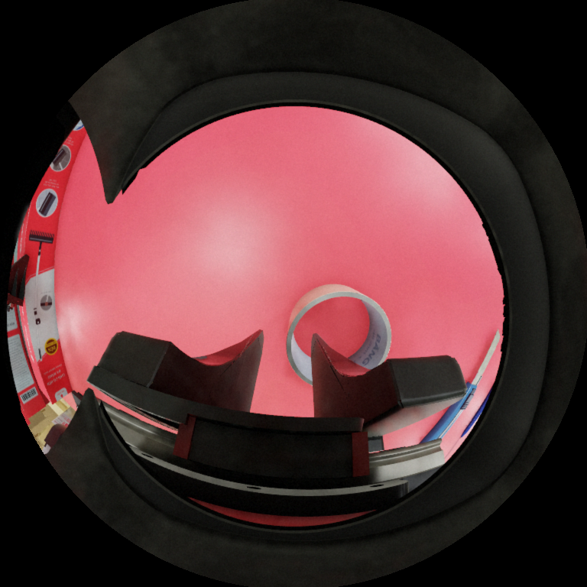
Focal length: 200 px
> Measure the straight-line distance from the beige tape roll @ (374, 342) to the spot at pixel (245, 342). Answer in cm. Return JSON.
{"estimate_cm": 12.3}
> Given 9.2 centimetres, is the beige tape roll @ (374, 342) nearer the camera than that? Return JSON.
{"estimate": false}
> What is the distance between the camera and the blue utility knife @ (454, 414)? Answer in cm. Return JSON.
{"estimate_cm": 19.7}
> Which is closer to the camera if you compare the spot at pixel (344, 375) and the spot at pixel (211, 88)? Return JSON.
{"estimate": "spot at pixel (211, 88)"}
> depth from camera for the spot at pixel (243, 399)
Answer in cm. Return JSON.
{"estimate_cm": 9.7}
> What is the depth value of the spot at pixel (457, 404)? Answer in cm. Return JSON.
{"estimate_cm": 19.9}
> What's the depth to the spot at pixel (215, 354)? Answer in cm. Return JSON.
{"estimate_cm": 8.5}
